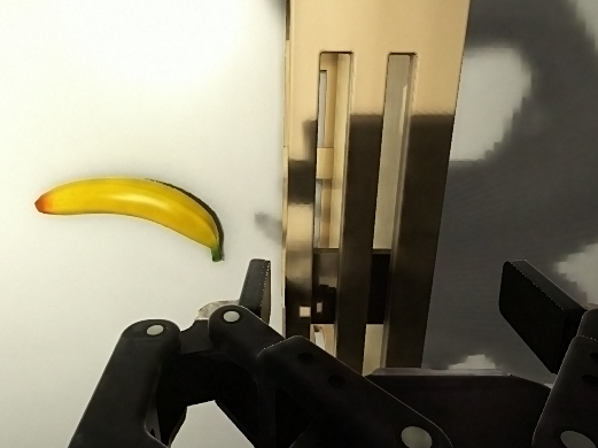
From the hand's current position, the yellow banana at (77, 193) is to the left.
The lateral shift required before the jaws line up with point (209, 154) is 4.7 inches to the left.
The yellow banana at (77, 193) lies ahead of the gripper tips, along the gripper axis, by 8.7 inches.
The distance between the lens and point (209, 154) is 16.4 inches.
